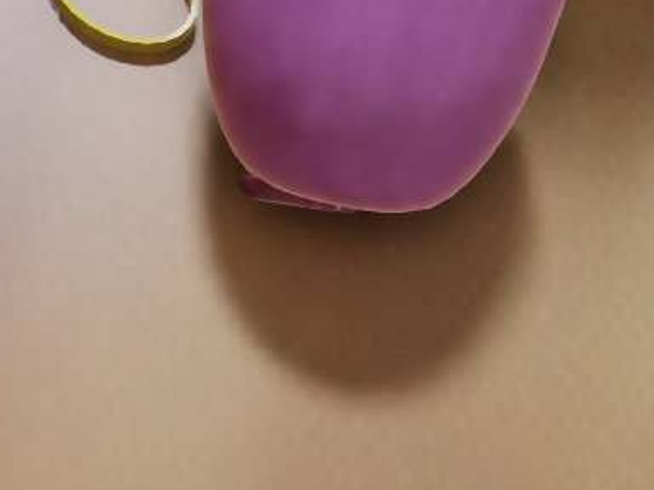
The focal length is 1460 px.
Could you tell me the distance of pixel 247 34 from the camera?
0.135 meters

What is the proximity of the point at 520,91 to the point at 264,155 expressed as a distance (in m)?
0.026

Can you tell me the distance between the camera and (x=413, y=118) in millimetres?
134

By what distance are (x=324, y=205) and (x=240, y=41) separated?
0.021 m

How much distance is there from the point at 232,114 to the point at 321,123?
11 mm

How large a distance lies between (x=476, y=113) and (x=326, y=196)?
0.054 feet

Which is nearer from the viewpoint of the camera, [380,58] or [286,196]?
[380,58]

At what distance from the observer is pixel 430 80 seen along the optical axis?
0.133 metres

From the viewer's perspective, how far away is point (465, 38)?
13.2 centimetres

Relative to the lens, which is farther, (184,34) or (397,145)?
(184,34)

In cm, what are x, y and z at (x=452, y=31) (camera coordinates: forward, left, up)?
(13.1, -1.1, 1.9)

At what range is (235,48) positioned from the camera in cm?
13.7

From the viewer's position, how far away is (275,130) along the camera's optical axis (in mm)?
137

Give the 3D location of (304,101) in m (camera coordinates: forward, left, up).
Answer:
(0.134, 0.002, 0.013)

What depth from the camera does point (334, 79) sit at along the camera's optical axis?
132 mm

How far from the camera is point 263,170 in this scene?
143mm
